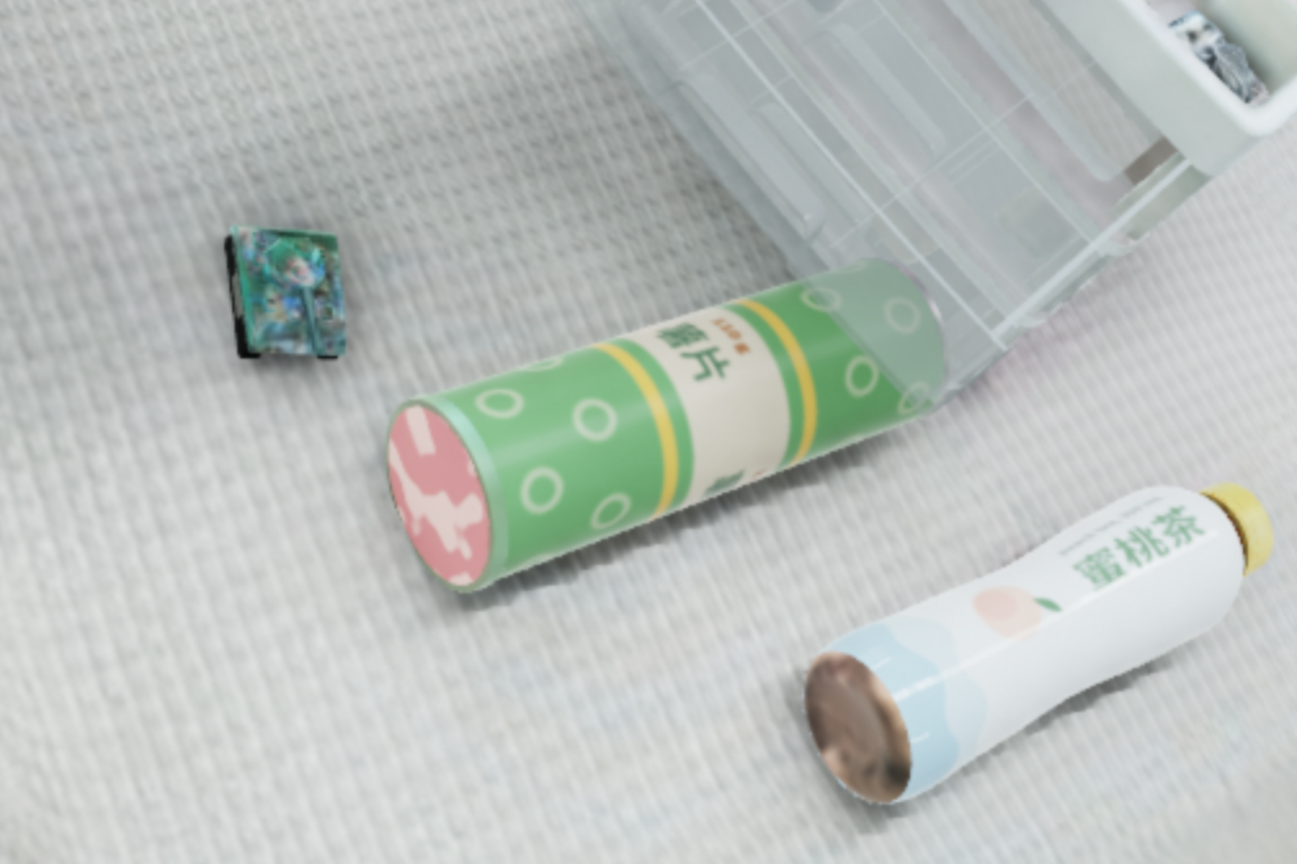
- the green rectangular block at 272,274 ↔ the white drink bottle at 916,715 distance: 269 mm.
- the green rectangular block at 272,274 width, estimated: 38 mm.
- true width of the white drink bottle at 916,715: 53 mm.
